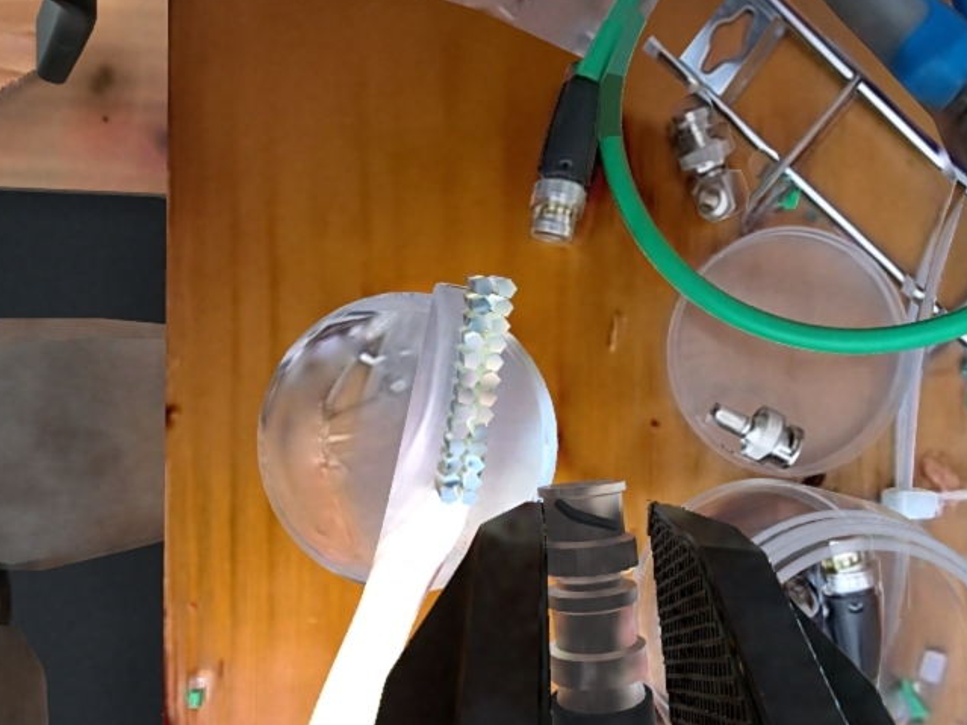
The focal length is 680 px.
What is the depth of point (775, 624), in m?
0.06
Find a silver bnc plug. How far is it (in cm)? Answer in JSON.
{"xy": [784, 436], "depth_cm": 17.1}
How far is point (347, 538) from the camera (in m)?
0.18
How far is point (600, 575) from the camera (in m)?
0.09
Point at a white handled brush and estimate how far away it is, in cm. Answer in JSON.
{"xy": [427, 457], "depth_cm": 14.8}
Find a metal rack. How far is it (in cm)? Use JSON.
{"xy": [727, 32], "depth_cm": 18.0}
